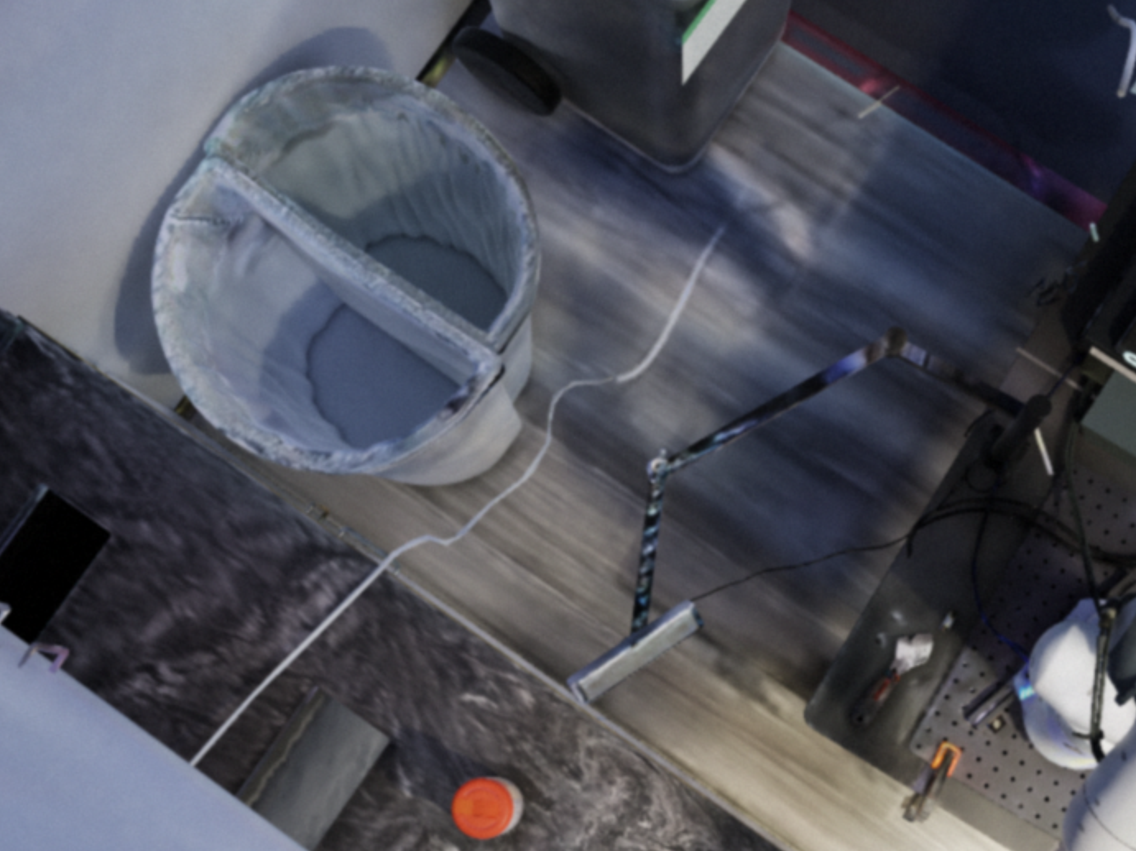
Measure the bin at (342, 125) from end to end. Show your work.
True size ~ 51.5 cm
Endpoints: (272, 80), (535, 295)
Size in pixels = sqrt((535 - 272)**2 + (295 - 80)**2) = 340 px
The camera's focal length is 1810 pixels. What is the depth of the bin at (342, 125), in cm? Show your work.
Distance from the camera = focal length * true size / size in pixels = 1810 * 51.5 / 340 = 274.2 cm
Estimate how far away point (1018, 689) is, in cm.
237.3
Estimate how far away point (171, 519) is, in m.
2.454
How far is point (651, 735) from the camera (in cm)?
320.0
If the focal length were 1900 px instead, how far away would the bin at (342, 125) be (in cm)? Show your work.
Distance from the camera = focal length * true size / size in pixels = 1900 * 51.5 / 340 = 287.8 cm
